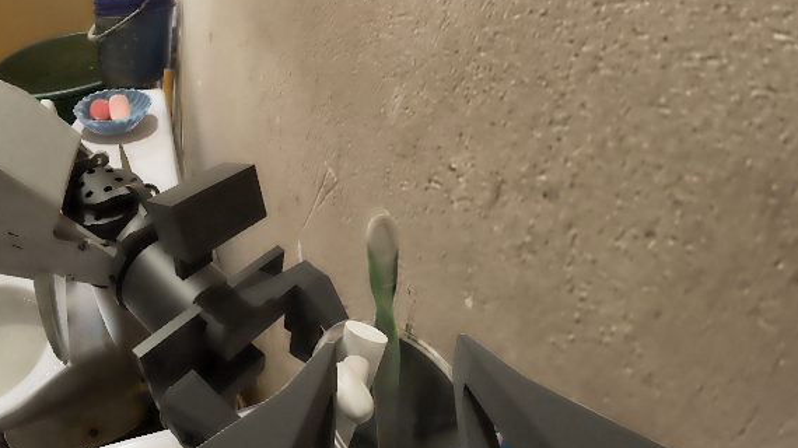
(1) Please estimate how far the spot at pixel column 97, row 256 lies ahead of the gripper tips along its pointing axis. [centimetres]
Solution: 10.3cm.
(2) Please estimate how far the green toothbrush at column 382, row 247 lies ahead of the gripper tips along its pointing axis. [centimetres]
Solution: 4.3cm.
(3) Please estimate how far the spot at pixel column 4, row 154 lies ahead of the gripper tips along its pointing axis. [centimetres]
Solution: 7.7cm.
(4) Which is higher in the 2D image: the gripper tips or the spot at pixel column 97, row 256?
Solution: The spot at pixel column 97, row 256.
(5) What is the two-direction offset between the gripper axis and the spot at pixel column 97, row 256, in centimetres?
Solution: 17.3cm to the left, 2.2cm down.
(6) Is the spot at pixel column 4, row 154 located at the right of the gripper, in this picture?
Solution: No.
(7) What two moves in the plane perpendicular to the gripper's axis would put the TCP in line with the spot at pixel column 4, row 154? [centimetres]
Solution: 20.5cm to the left, 5.3cm up.
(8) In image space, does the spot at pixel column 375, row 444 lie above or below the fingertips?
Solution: Below.
